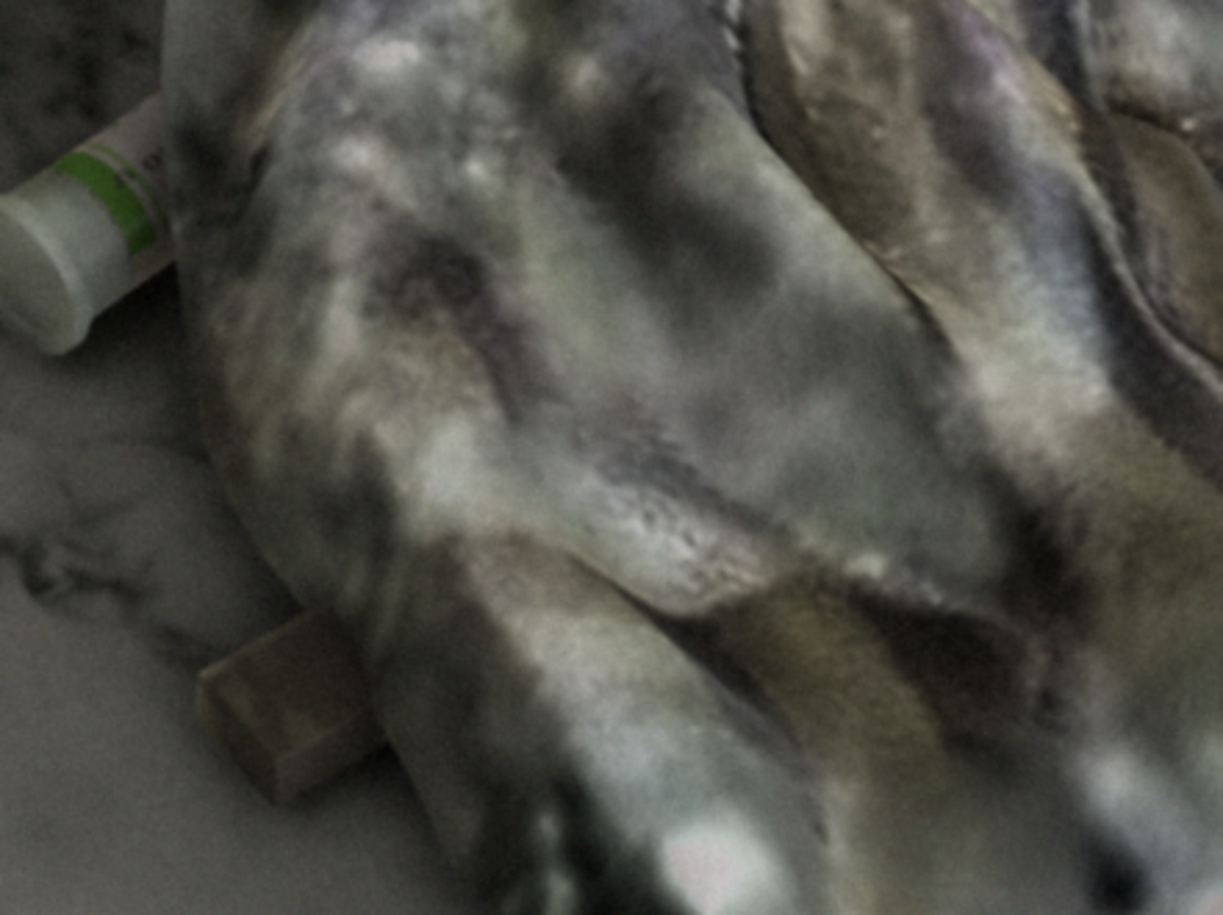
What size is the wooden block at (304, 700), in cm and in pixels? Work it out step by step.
Physical span: about 3.0 cm
Endpoints: (221, 748), (363, 668)
Apparent span = sqrt((363 - 221)^2 + (748 - 668)^2) = 163 px
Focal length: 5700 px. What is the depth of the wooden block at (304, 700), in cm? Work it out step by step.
Depth = focal length * physical span / apparent span = 5700 * 3.0 / 163 = 104.9 cm
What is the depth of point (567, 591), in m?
1.01
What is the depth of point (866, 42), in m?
1.09
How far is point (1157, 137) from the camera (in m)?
1.11
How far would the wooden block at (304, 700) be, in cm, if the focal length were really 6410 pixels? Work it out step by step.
Depth = focal length * physical span / apparent span = 6410 * 3.0 / 163 = 118.0 cm
